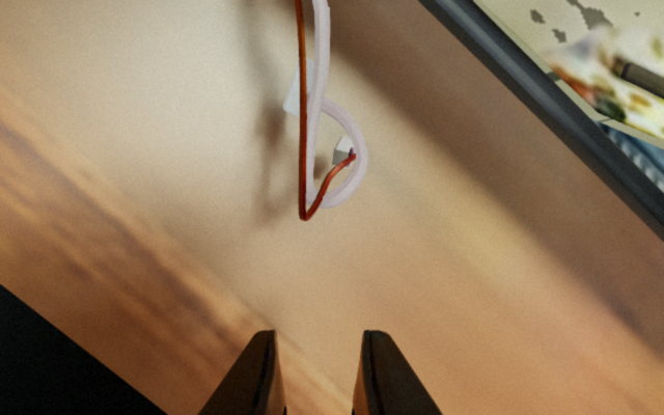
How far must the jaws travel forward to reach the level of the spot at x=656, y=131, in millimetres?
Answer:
85 mm or so.
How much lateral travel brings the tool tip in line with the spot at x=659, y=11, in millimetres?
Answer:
Maybe 97 mm right.
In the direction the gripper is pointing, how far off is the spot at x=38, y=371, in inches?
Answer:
The spot at x=38, y=371 is 9.3 in ahead.
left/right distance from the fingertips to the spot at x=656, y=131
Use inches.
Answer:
Roughly 3.8 in right for the spot at x=656, y=131.
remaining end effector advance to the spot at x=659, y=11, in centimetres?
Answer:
10.2 cm in the pointing direction.
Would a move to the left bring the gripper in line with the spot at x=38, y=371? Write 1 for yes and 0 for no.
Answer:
1
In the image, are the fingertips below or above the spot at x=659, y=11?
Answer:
In the image, the fingertips are below the spot at x=659, y=11.
